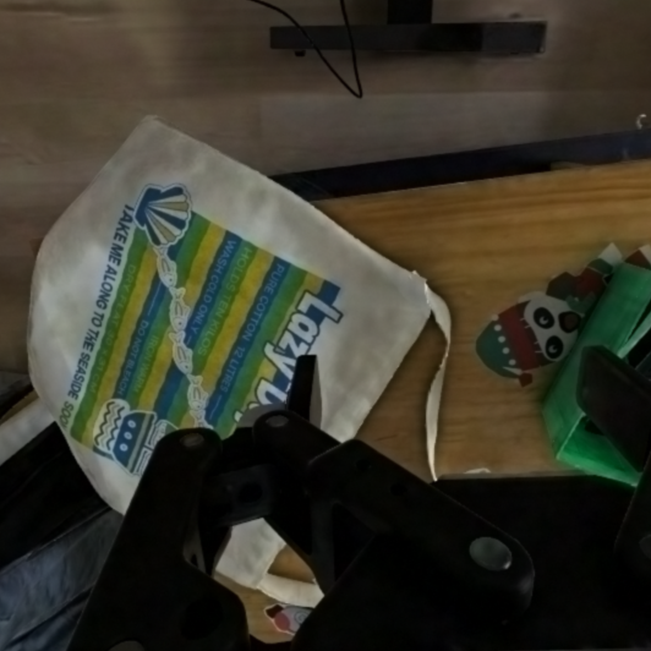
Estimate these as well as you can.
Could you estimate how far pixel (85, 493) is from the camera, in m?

0.864 m.

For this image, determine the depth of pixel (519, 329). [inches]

13.8 in.

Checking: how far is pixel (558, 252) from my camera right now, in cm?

32.6 cm.

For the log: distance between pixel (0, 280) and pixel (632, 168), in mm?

1744 mm.

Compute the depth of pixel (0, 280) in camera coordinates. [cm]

154.2 cm.

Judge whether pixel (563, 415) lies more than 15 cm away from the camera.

Yes.

